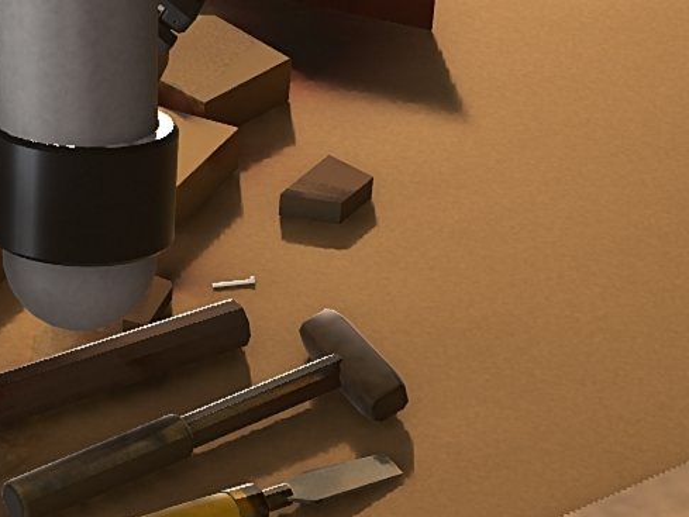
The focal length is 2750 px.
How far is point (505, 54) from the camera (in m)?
2.299
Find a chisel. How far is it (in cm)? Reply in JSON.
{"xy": [303, 486], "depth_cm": 182.7}
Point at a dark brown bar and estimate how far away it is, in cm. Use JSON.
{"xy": [50, 383], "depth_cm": 187.4}
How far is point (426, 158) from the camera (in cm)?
216.8
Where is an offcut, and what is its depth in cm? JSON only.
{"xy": [333, 192], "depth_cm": 208.9}
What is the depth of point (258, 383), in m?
1.932
